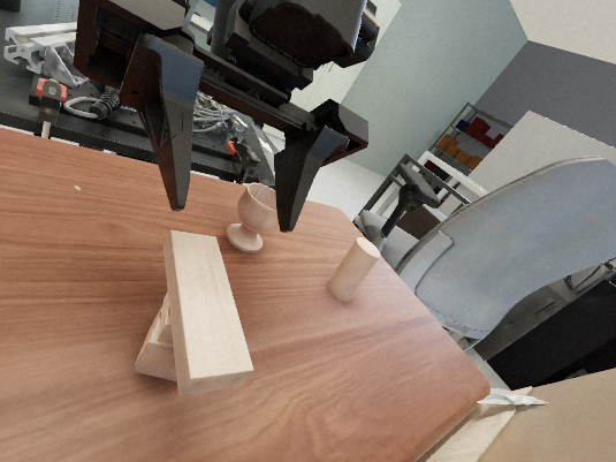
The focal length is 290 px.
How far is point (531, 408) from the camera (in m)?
0.281
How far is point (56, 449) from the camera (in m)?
0.125
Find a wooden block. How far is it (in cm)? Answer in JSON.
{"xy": [162, 335], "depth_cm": 14.9}
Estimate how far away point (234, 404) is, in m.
0.177
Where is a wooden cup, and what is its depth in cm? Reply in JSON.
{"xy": [259, 209], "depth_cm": 27.1}
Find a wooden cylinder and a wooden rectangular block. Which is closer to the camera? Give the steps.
Wooden cylinder: pixel (358, 251), depth ≈ 30.7 cm
Wooden rectangular block: pixel (197, 357), depth ≈ 12.4 cm
Compare the depths: 12.4 < 30.7
Closer to the camera: wooden rectangular block
